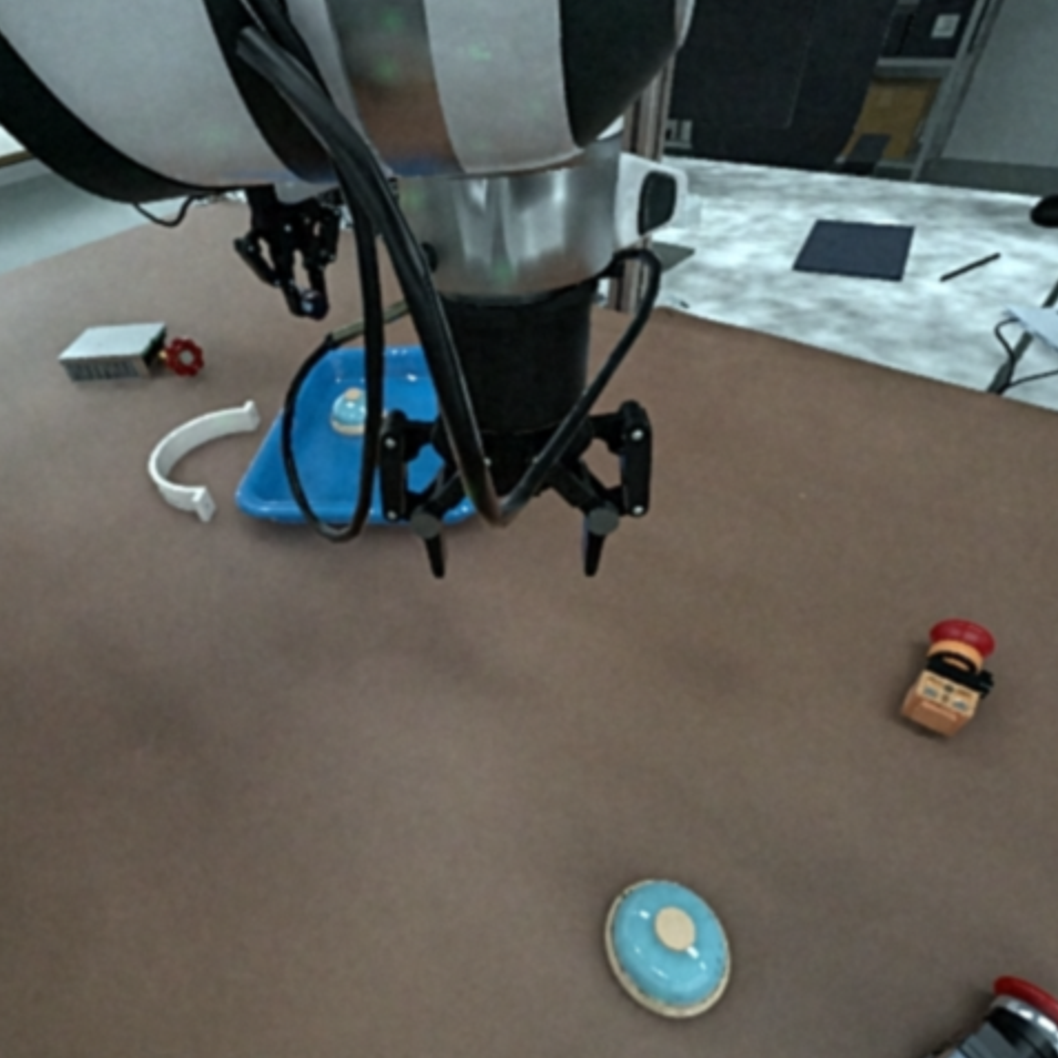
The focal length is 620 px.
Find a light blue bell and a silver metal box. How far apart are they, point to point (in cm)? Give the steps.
Light blue bell: at (690, 945), depth ≈ 32.7 cm
Silver metal box: at (96, 349), depth ≈ 91.3 cm
Offset across the image ≈ 82.4 cm
Depth offset = 91.3 - 32.7 = 58.6 cm
Total distance = sqrt(offset across the image^2 + depth offset^2) = sqrt(82.4^2 + 58.6^2) = 101.1 cm
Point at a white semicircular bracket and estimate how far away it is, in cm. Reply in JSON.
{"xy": [205, 502], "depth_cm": 66.6}
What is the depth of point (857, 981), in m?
0.34
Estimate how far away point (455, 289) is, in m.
0.24
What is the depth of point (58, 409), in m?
0.88
